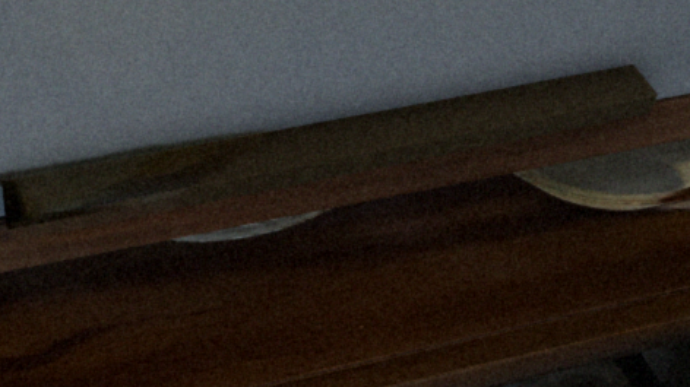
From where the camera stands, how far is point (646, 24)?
461 mm

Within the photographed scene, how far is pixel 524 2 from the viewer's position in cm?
43.5

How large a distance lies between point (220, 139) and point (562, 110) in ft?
0.45

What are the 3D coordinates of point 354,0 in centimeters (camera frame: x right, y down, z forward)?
(0.3, -7.1, 41.1)

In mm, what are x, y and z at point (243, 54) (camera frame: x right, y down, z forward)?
(-37, -51, 413)

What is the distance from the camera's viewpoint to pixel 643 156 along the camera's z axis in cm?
70.1

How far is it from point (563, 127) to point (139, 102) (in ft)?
0.56

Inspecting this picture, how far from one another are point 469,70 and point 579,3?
1.98 inches

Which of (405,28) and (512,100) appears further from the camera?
(512,100)

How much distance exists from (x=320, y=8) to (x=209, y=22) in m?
0.04

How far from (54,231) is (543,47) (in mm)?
204

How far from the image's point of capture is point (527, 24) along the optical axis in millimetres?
443

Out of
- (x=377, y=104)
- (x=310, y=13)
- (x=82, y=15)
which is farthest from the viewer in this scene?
(x=377, y=104)

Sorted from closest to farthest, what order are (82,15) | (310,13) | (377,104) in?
(82,15)
(310,13)
(377,104)

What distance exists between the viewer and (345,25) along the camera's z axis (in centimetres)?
41.8

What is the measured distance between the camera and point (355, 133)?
44.1 centimetres

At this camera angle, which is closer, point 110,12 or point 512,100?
point 110,12

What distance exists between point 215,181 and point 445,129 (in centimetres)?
9.3

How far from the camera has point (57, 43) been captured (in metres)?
0.39

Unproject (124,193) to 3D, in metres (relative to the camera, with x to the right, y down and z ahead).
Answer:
(-0.081, 0.000, 0.416)

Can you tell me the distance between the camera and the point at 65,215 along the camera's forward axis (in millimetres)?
410

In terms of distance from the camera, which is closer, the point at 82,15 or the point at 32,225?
the point at 82,15

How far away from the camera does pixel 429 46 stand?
0.44 meters
